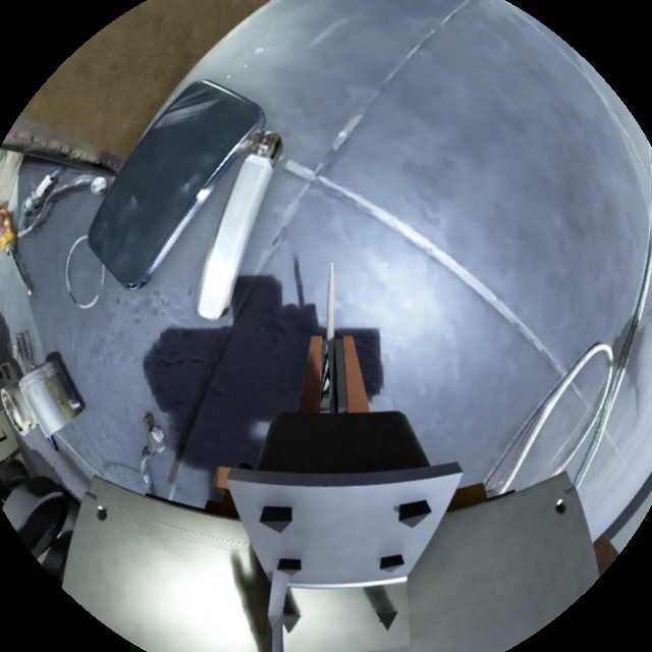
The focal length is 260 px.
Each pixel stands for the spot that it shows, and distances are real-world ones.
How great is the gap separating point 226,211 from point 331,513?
0.142m

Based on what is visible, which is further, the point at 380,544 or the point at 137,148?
the point at 137,148

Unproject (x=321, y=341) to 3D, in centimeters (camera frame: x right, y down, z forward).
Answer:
(-0.2, 0.7, 10.6)

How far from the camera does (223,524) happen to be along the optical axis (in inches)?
1.67

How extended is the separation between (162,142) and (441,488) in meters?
0.212

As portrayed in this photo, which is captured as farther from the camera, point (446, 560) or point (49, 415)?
point (49, 415)

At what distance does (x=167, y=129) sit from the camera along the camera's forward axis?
11.5 centimetres

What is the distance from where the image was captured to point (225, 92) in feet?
0.362

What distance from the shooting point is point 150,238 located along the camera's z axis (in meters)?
0.133

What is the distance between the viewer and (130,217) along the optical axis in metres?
0.129

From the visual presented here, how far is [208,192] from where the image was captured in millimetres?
133

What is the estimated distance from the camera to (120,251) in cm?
13.4

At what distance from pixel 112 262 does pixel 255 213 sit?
11.4 cm

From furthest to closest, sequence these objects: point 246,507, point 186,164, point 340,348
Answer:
1. point 186,164
2. point 340,348
3. point 246,507

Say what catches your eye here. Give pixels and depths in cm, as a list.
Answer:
- white lighter (256, 183): 12.1 cm
- black mobile phone (213, 127): 11.7 cm
- silver piston (45, 378): 13.2 cm

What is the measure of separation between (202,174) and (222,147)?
0.84 inches

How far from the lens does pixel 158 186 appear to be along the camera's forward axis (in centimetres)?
12.5

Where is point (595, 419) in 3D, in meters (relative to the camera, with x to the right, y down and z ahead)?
(0.364, 0.126, 0.190)
